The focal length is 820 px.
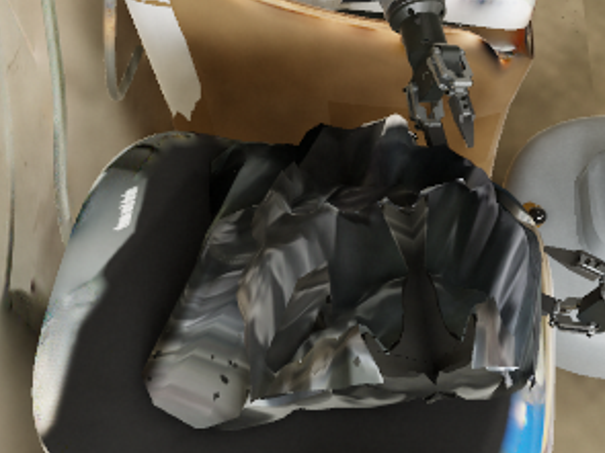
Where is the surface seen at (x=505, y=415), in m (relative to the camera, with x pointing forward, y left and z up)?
(0.881, -0.221, -0.205)

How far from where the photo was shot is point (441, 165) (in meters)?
0.894

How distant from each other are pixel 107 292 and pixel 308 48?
1.559ft

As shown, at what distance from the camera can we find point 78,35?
51.16 inches

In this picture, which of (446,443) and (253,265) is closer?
(253,265)

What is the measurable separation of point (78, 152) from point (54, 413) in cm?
56.7

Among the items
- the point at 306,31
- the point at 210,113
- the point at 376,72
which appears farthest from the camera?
the point at 210,113

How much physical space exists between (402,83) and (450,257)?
1.559 ft

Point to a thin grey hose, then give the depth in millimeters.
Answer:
(109, 74), 1211 millimeters

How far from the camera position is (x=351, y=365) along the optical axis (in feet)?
2.382

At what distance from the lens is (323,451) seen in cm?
85.3

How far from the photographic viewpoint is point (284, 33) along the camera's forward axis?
3.745ft

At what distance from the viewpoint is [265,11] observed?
110.0 centimetres

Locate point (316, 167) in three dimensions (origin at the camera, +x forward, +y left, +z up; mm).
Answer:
(923, -16, 67)

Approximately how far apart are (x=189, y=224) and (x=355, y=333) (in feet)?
1.002

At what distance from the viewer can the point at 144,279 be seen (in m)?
0.904

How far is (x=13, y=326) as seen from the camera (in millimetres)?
1094

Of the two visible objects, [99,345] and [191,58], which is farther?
[191,58]
